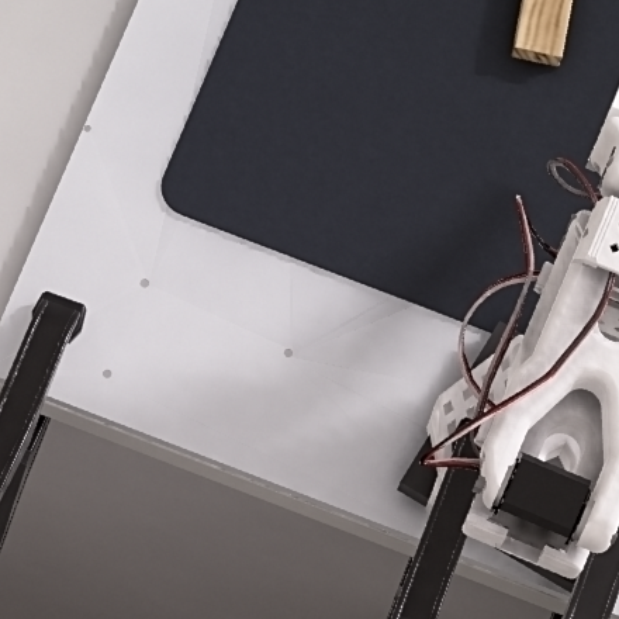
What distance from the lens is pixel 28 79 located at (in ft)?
4.855

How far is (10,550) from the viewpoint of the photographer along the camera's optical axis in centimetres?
176.9

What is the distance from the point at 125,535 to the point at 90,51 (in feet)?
0.974

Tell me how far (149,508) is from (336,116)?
0.250 m

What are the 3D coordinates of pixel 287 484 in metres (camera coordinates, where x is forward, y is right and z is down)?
(1.415, -0.009, 0.076)

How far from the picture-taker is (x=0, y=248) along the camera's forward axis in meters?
1.449

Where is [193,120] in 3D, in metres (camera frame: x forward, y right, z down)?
(1.471, -0.052, -0.085)

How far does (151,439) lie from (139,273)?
77 millimetres

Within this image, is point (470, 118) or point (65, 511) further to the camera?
point (65, 511)

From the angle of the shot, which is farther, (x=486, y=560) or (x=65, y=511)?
(x=65, y=511)

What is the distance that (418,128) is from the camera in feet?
4.858

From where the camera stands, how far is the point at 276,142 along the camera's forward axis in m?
1.471

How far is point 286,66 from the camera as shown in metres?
1.485

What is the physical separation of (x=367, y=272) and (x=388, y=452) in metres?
0.084

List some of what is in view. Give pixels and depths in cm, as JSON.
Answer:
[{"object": "wooden block", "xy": [536, 3], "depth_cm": 149.8}]

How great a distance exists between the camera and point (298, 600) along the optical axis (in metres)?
1.663

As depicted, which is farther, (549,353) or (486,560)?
(486,560)

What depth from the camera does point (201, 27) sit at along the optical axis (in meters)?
1.490
